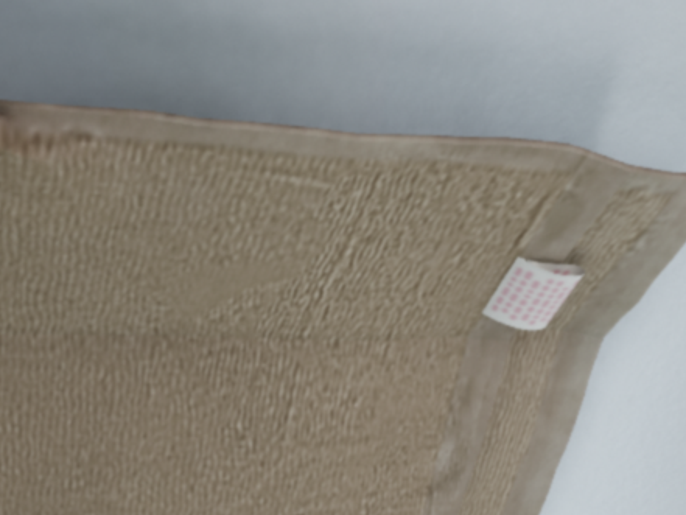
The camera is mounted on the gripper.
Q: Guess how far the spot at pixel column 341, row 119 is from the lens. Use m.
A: approx. 0.280 meters
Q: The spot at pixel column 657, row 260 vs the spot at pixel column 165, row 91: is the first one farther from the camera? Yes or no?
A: yes
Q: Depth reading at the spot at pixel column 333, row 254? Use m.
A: approx. 0.272 meters
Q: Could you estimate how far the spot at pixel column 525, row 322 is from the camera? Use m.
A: approx. 0.306 meters
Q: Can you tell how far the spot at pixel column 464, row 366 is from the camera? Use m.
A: approx. 0.320 meters
